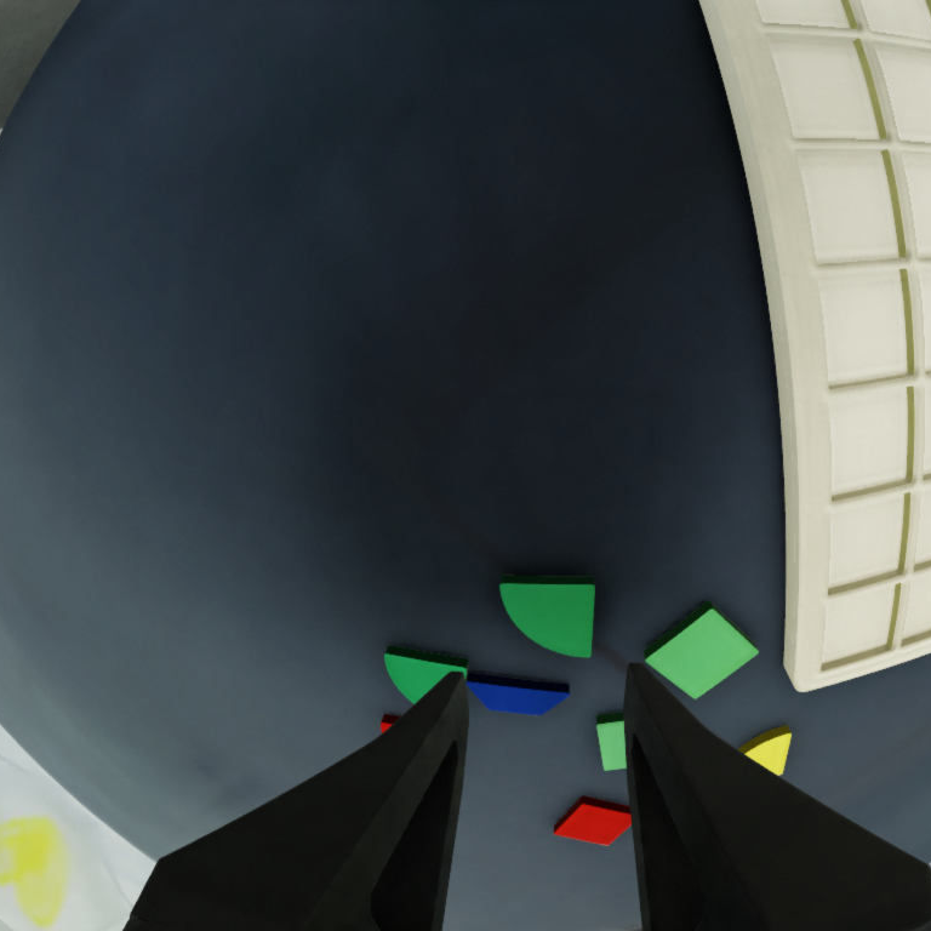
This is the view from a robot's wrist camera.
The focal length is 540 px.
Question: Determine whether the point at (558, 835) is within 9 inches of the end-effector fingertips.
Answer: yes

Question: Determine whether the point at (810, 370) is within 9 inches of the end-effector fingertips.
Answer: yes

